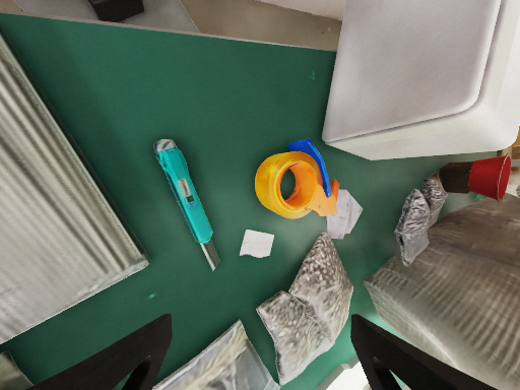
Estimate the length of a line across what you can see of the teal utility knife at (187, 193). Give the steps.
Physical size ≈ 17.5 cm
Edges: (167, 151), (219, 261)
Apparent size = √((219 − 167)² + (261 − 151)²) = 122 px
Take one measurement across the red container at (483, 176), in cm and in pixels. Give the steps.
Physical size ≈ 12.2 cm
Edges: (484, 195), (494, 157)
Apparent size = √((494 − 484)² + (195 − 157)²) = 39 px
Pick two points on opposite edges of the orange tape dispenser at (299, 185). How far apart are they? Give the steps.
Physical size ≈ 11.6 cm
Edges: (266, 207), (325, 169)
Apparent size = √((325 − 266)² + (207 − 169)²) = 70 px
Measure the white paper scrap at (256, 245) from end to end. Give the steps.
Physical size ≈ 4.7 cm
Edges: (254, 256), (259, 231)
Apparent size = √((259 − 254)² + (256 − 231)²) = 25 px
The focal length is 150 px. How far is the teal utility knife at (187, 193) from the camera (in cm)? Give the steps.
Distance = focal length × physical size ÷ apparent size = 150 × 17.5 ÷ 122 = 21.5 cm
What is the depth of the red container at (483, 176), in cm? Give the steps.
Distance = focal length × physical size ÷ apparent size = 150 × 12.2 ÷ 39 = 46.9 cm
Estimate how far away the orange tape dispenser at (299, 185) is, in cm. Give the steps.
Distance = focal length × physical size ÷ apparent size = 150 × 11.6 ÷ 70 = 24.9 cm
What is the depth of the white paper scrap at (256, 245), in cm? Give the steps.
Distance = focal length × physical size ÷ apparent size = 150 × 4.7 ÷ 25 = 28.2 cm
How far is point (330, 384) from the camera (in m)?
0.415
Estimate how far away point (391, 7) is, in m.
0.217
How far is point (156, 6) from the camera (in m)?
0.583
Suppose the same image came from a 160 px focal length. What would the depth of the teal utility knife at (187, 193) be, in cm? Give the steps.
Distance = focal length × physical size ÷ apparent size = 160 × 17.5 ÷ 122 = 23.0 cm
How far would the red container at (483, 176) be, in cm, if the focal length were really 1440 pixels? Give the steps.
Distance = focal length × physical size ÷ apparent size = 1440 × 12.2 ÷ 39 = 450.5 cm
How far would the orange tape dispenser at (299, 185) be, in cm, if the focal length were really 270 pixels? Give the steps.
Distance = focal length × physical size ÷ apparent size = 270 × 11.6 ÷ 70 = 44.7 cm
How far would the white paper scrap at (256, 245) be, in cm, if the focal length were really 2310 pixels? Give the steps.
Distance = focal length × physical size ÷ apparent size = 2310 × 4.7 ÷ 25 = 434.3 cm
